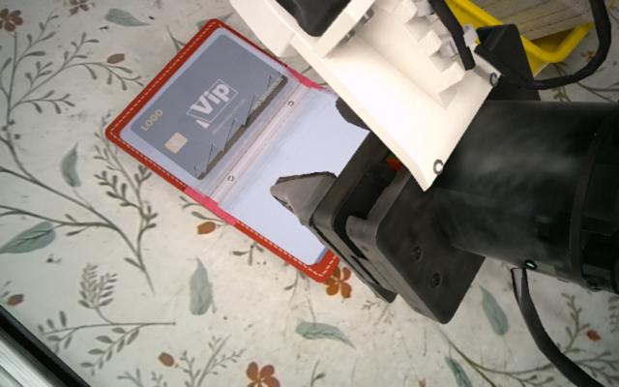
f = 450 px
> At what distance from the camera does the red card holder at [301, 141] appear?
The depth is 25.9 centimeters.
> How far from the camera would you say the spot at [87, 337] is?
The depth is 23.0 centimeters.
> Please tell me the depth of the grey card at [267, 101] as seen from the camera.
About 27.3 centimeters.
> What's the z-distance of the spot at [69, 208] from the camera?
About 25.5 centimeters.
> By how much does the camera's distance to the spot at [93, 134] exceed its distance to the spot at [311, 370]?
By about 4.6 centimeters.
